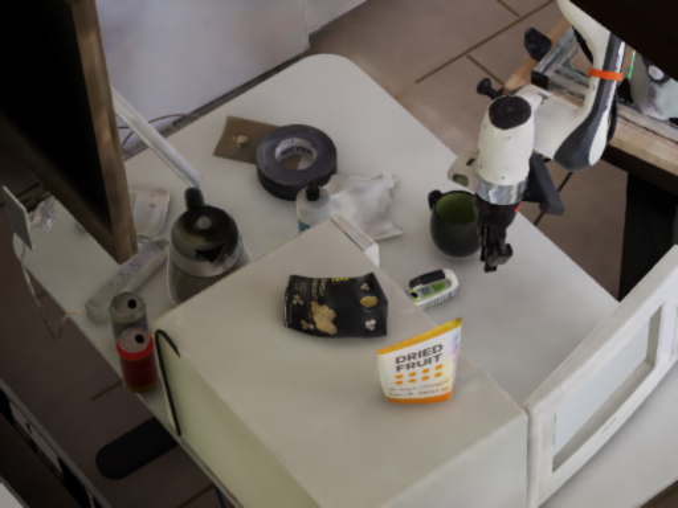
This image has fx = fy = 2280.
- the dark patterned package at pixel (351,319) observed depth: 3.68 meters
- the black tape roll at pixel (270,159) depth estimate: 4.31 meters
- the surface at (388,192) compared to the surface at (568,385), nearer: the surface at (568,385)
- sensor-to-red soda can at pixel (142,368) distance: 3.97 meters
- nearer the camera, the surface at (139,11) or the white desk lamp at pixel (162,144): the white desk lamp at pixel (162,144)
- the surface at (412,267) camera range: 4.19 meters
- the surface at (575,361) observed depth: 3.65 meters
